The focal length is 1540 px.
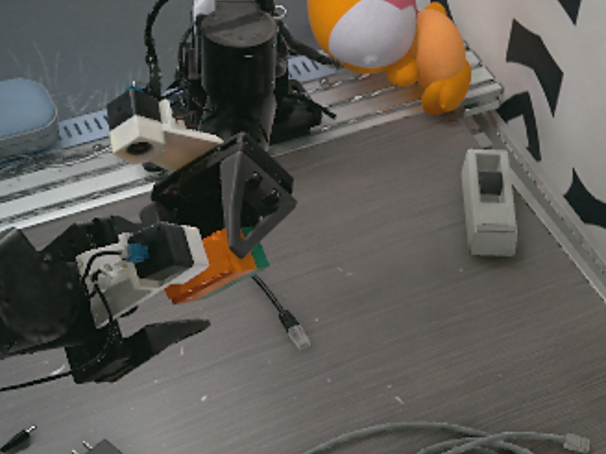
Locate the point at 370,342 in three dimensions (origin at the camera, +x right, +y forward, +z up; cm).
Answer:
(6.4, 145.5, -10.9)

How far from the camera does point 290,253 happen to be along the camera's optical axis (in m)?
1.528

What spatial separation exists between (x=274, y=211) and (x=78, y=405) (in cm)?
31.7

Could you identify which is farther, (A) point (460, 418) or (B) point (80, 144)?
(B) point (80, 144)

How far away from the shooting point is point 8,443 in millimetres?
1349

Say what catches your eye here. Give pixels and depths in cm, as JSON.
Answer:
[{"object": "grey coiled network cable", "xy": [579, 445], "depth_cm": 137.1}, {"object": "orange plush toy", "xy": [398, 39], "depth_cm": 165.0}]

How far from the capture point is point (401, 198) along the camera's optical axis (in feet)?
5.210

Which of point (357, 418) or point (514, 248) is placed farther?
point (514, 248)

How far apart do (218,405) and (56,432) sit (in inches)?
5.71

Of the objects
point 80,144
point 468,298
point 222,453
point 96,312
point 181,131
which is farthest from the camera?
point 80,144

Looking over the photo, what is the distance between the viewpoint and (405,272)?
1.519 metres

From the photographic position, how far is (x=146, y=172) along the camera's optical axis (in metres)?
1.595

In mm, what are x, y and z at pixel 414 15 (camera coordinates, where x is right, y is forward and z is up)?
(122, 1679, 230)

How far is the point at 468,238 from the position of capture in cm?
154.6

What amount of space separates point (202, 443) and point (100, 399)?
103mm

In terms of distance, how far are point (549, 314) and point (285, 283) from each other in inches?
10.19

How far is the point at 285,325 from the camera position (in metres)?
1.452

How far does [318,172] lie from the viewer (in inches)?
63.26
